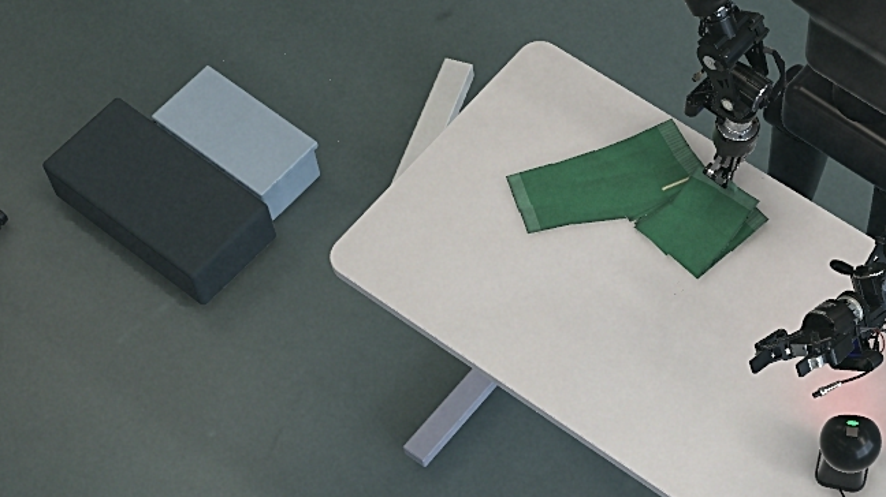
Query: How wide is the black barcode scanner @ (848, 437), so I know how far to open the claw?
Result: 0.3 feet.
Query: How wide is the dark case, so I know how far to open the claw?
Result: 0.8 feet.
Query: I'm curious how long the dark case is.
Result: 1.6 feet.
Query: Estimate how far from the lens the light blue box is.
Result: 14.6 feet.
